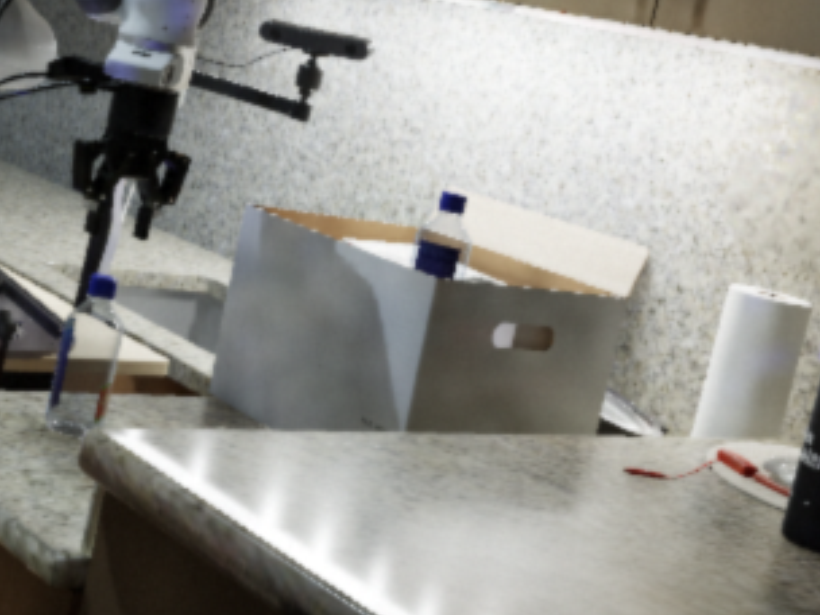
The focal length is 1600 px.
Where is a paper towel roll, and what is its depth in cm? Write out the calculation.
Pixel: (729, 397)
Endpoints: (712, 358), (792, 378)
Size in pixels = √((792 − 712)² + (378 − 358)²) = 82 px
Real size ≈ 10.4 cm
Depth = focal length × real size ÷ size in pixels = 1600 × 10.4 ÷ 82 = 202.9 cm
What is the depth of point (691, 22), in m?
2.033
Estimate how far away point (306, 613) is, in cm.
114.5
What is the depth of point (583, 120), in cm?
256.4
